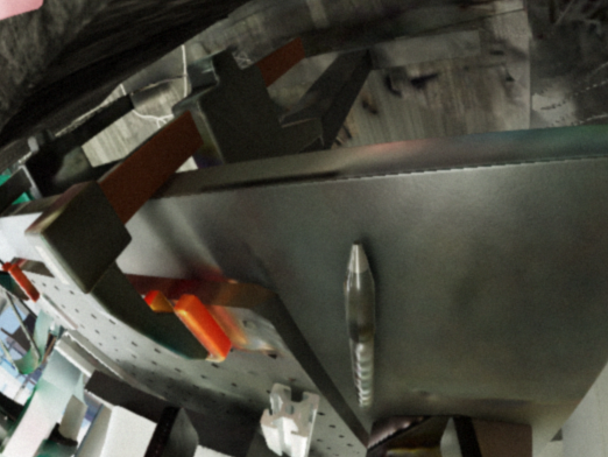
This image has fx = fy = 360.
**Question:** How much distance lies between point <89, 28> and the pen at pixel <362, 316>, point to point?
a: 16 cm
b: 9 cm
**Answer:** a: 16 cm

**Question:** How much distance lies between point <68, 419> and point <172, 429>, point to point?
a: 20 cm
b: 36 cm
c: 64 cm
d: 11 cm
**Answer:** b: 36 cm

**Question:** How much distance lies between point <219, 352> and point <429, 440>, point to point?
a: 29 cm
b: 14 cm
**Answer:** b: 14 cm

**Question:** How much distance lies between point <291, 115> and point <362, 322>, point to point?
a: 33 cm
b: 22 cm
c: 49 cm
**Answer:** c: 49 cm

